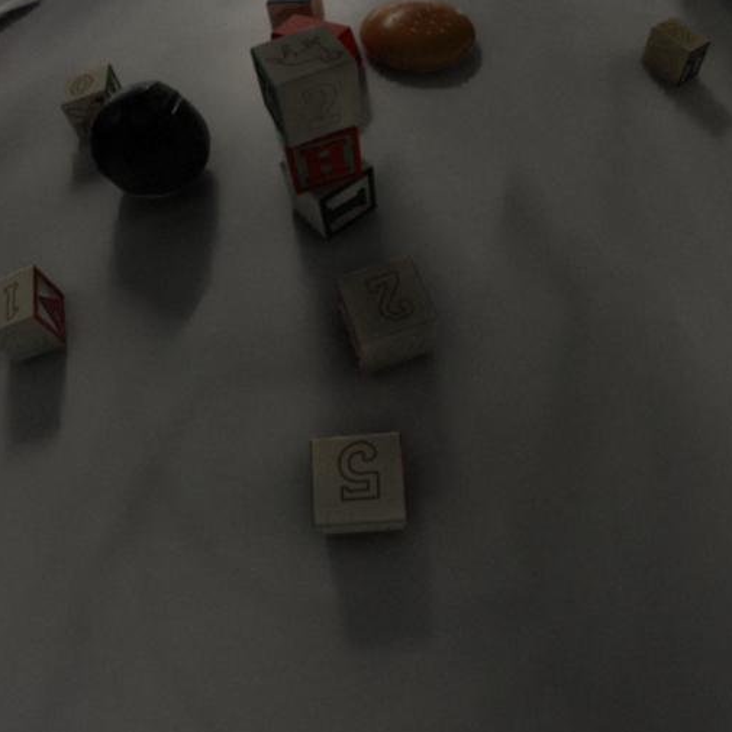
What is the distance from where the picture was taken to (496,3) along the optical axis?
315 millimetres

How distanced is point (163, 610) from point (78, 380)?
0.362ft

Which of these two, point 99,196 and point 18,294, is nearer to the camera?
point 18,294

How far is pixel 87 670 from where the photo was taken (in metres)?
0.18

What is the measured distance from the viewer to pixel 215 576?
19.6 centimetres

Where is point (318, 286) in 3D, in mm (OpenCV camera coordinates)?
(-21, -35, 239)

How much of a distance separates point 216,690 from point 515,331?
18.7cm

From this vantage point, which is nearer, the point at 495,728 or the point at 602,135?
the point at 495,728

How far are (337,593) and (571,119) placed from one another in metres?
0.26

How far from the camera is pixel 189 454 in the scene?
0.702 ft

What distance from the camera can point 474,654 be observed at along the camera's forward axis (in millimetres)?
181

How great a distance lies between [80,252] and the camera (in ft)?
0.84

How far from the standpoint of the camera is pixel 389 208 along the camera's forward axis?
9.95 inches

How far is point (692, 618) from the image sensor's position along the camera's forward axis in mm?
178

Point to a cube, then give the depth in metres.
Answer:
(373, 305), 0.200 metres

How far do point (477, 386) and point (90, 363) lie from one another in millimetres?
171

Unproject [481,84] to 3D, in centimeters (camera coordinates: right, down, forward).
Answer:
(6.9, -15.9, 28.3)

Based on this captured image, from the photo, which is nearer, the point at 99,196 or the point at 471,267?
the point at 471,267
